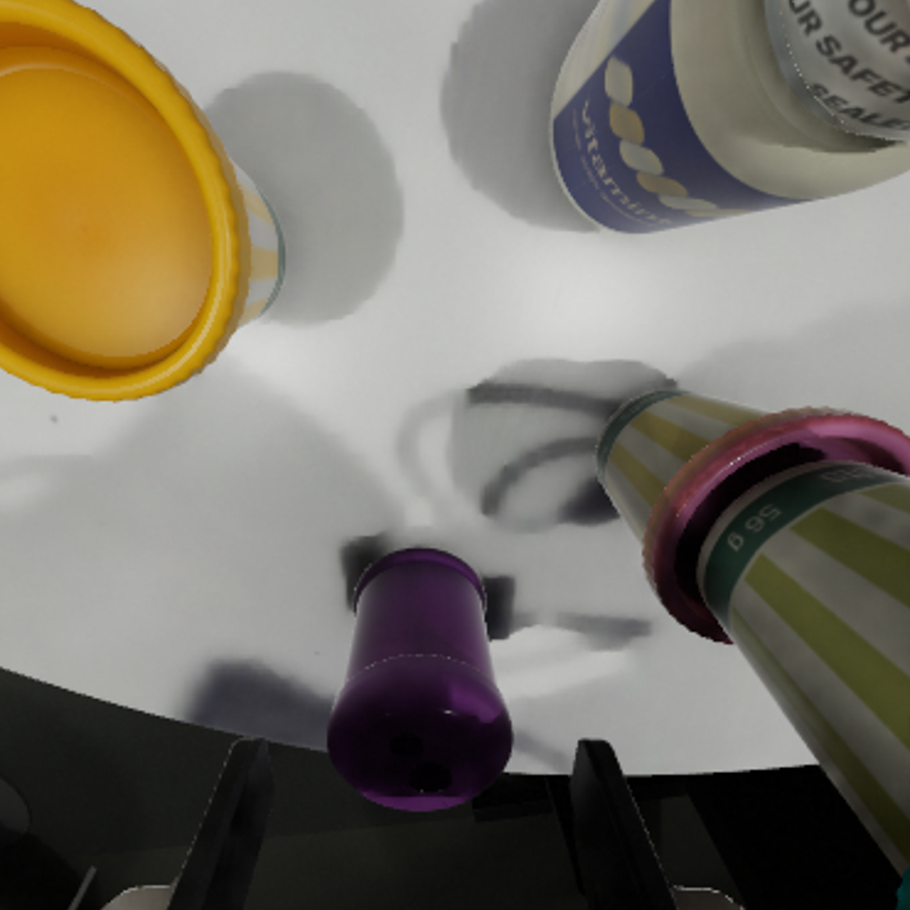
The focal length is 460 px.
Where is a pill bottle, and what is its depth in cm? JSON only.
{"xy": [675, 148], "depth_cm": 6.4}
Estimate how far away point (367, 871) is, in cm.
151.1
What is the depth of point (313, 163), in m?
0.107
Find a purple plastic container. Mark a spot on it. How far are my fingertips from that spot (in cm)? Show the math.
Where the fingertips would meet: pixel (421, 736), depth ≈ 11.4 cm
Purple plastic container: pixel (434, 586), depth ≈ 13.5 cm
Forward = object depth - fingertip depth = 13.5 - 11.4 = 2.1 cm
Right of the fingertips ≈ 0.4 cm
Down from the fingertips ≈ -3.3 cm
Total distance = √(forward² + right² + down²) = √(2.1² + 0.4² + (-3.3)²) = 3.9 cm
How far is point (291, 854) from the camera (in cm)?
147.1
